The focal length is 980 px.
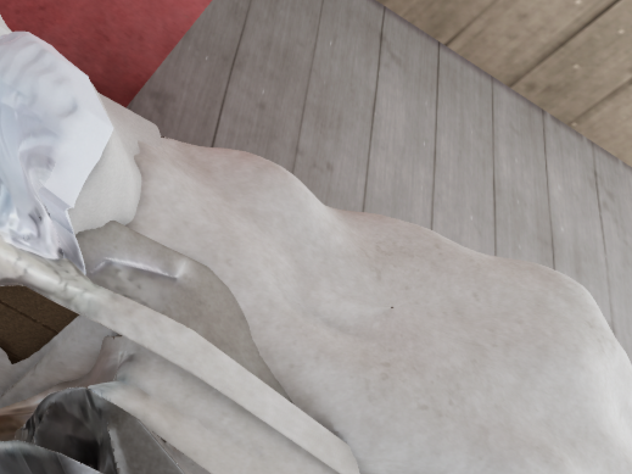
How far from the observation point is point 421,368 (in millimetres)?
1130

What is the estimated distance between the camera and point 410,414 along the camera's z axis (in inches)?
43.29

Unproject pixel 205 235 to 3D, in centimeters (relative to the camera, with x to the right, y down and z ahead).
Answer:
(-12.7, -0.2, 110.7)

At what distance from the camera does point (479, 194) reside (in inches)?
83.13

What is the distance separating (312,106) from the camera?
1921 millimetres

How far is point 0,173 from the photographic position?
0.91 metres

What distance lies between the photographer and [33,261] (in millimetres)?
914

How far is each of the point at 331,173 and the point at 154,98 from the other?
0.38m

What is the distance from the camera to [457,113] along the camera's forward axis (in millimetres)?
2221

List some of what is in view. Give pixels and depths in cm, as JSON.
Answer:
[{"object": "white plastic bag", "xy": [49, 144], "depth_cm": 86.6}, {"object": "dirty white tarp", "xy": [370, 408], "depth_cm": 109.4}]

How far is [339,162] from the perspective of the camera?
188.3 cm

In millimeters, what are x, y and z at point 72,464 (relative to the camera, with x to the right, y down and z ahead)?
(-222, 207, 880)
